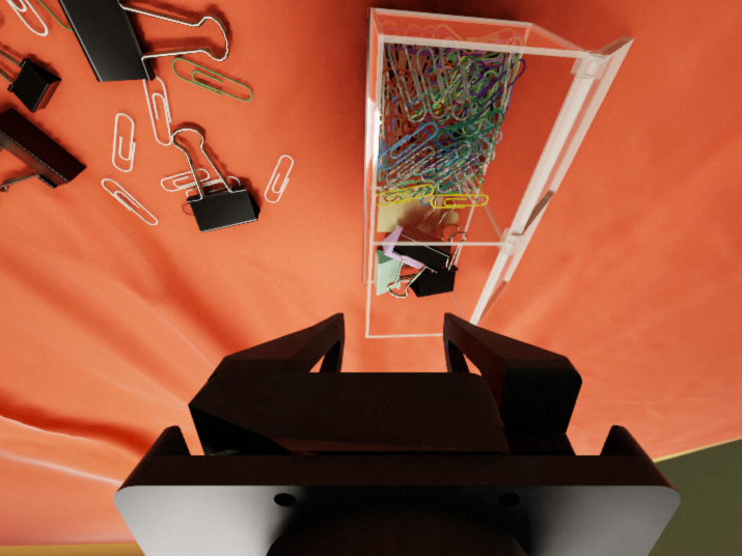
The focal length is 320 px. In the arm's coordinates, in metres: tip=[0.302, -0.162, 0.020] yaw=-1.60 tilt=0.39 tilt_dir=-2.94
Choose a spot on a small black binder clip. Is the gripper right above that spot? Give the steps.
Small black binder clip: pixel (36, 82)
Where the gripper would land: (383, 234)
Gap right in the image ≈ -0.139 m
Gap up in the image ≈ 0.092 m
Image right, in the arm's axes = (cos(yaw), sin(yaw)) = (cos(-1.60), sin(-1.60)) = (-0.029, -1.000)
Image up, in the arm's axes = (-sin(yaw), cos(yaw)) = (1.000, -0.029)
Move = gap right × image right + gap up × image up = -0.139 × (-0.029, -1.000) + 0.092 × (1.000, -0.029) = (0.096, 0.136) m
Target = tip + move = (0.302, -0.162) + (0.096, 0.136) = (0.398, -0.026) m
Length of the move = √(0.096² + 0.136²) = 0.166 m
Lined up (within 0.02 m)? 0.166 ≥ 0.02, so no
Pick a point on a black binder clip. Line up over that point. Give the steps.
Black binder clip: pixel (244, 210)
Where the gripper would land: (383, 234)
Gap right in the image ≈ -0.076 m
Gap up in the image ≈ 0.030 m
Image right, in the arm's axes = (cos(yaw), sin(yaw)) = (cos(-1.60), sin(-1.60)) = (-0.029, -1.000)
Image up, in the arm's axes = (-sin(yaw), cos(yaw)) = (1.000, -0.029)
Move = gap right × image right + gap up × image up = -0.076 × (-0.029, -1.000) + 0.030 × (1.000, -0.029) = (0.032, 0.075) m
Target = tip + move = (0.302, -0.162) + (0.032, 0.075) = (0.334, -0.087) m
Length of the move = √(0.032² + 0.075²) = 0.082 m
Lined up to begin with (within 0.02 m)? 0.082 ≥ 0.02, so no
